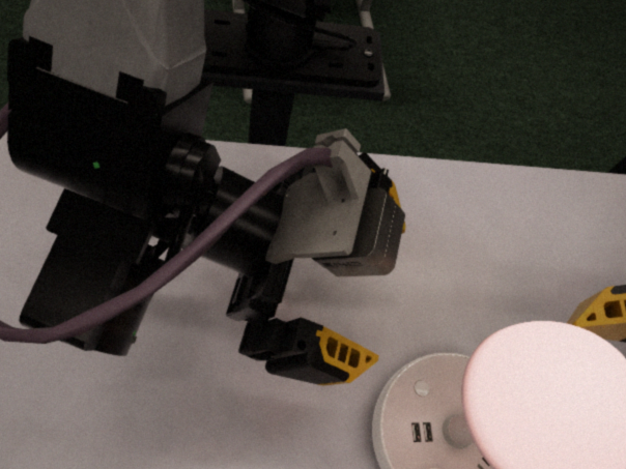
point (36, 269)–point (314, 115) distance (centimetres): 96.2
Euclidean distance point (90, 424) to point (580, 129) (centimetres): 138.0
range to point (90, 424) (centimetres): 40.7
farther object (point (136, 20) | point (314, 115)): point (314, 115)
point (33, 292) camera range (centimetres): 29.2
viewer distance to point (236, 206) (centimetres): 25.2
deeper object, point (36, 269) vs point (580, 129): point (580, 129)
